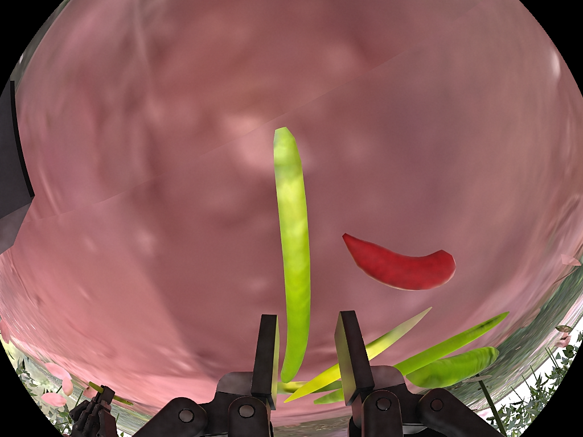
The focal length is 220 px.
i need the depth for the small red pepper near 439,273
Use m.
around 0.08 metres
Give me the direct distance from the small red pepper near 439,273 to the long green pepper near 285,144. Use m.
around 0.09 metres
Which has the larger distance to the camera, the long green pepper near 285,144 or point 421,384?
point 421,384
